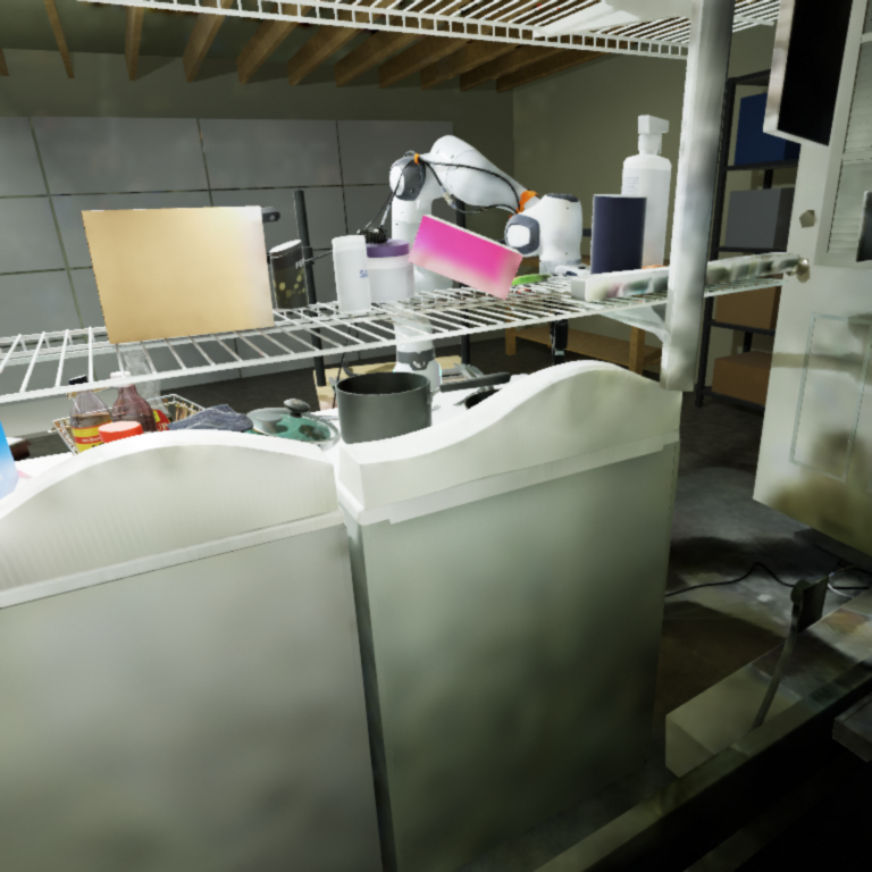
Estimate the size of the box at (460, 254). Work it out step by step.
Actual span ≈ 14.6 cm
Opposite edges: (415, 236), (514, 276)
Span in the image = √((514 − 415)² + (276 − 236)²) = 107 px
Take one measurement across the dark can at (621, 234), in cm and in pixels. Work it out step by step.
Actual span ≈ 8.1 cm
Opposite edges: (591, 233), (643, 236)
Span in the image = √((643 − 591)² + (236 − 233)²) = 52 px
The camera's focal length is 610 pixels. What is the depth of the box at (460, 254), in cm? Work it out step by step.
Depth = focal length × actual span ÷ span in the image = 610 × 14.6 ÷ 107 = 83.2 cm
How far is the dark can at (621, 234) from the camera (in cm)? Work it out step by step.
Depth = focal length × actual span ÷ span in the image = 610 × 8.1 ÷ 52 = 95.0 cm
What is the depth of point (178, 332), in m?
0.686
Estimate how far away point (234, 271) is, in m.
0.691
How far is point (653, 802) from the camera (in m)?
1.248
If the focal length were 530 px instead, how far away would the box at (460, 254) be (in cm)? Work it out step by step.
Depth = focal length × actual span ÷ span in the image = 530 × 14.6 ÷ 107 = 72.3 cm
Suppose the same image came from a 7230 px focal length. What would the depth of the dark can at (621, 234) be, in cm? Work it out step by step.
Depth = focal length × actual span ÷ span in the image = 7230 × 8.1 ÷ 52 = 1126.2 cm
